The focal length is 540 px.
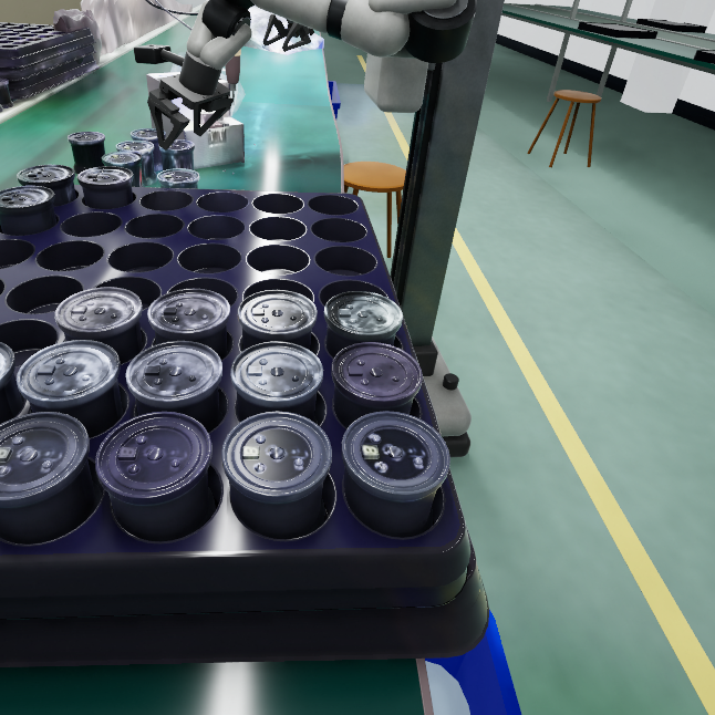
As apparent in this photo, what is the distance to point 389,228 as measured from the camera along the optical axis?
2363mm

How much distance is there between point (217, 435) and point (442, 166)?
0.946 m

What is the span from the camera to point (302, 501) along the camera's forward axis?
351mm

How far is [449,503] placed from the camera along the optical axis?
15.33 inches

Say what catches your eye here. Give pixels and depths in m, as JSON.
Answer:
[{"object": "black cylinder", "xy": [106, 184], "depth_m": 0.673}]

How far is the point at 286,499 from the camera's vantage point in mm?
335

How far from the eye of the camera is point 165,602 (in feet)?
1.136

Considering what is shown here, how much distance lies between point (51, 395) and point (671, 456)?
1737 mm

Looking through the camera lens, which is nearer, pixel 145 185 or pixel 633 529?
pixel 145 185

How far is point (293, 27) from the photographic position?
1.317m

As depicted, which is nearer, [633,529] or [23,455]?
[23,455]

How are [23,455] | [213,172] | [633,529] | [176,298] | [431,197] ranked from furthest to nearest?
[633,529], [431,197], [213,172], [176,298], [23,455]

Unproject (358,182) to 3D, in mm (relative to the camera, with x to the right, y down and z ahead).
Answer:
(-2, -661, 1982)

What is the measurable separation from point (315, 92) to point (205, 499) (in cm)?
176.5

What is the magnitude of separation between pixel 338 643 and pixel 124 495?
18.7 cm

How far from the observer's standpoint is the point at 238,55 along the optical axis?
103.1 centimetres

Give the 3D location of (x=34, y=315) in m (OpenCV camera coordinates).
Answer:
(-0.311, -0.041, 0.498)

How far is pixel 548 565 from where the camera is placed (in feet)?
4.453
